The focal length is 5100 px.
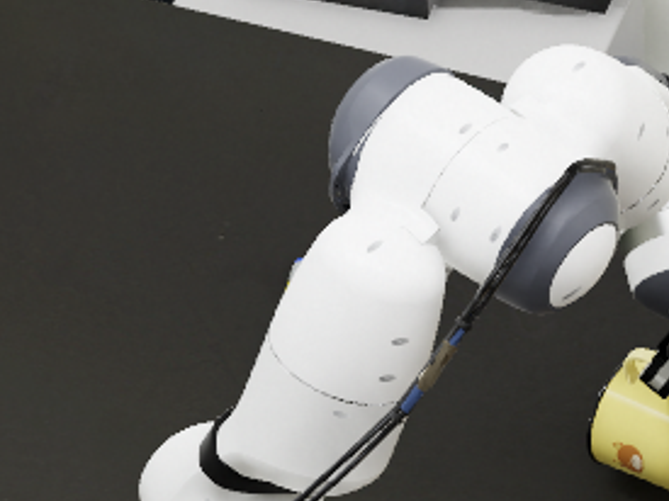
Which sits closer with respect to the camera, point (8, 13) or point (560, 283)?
point (560, 283)

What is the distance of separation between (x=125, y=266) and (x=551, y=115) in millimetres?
967

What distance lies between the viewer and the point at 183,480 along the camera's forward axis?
358.6 cm

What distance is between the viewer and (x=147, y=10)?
4642 mm

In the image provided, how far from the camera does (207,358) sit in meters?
4.324

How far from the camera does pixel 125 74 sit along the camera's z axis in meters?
4.583

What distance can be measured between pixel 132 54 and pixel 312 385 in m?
1.189

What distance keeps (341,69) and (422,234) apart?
44.77 inches

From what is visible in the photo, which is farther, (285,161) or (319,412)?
(285,161)

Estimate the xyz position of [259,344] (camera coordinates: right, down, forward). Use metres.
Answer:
(-0.064, 0.079, 4.334)

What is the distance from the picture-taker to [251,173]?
448.3cm

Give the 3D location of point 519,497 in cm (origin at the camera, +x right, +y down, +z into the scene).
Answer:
(15.2, 20.3, 419.2)

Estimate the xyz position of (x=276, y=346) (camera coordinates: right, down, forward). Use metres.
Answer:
(-0.040, 0.065, 3.472)

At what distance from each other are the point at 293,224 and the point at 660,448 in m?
0.476

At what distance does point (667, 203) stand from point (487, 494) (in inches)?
18.42

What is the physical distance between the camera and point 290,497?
358.3 cm

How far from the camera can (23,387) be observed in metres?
4.311

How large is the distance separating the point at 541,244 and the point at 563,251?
1.6cm

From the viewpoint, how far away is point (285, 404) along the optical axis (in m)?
3.472

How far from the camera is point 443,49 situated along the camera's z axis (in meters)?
4.876
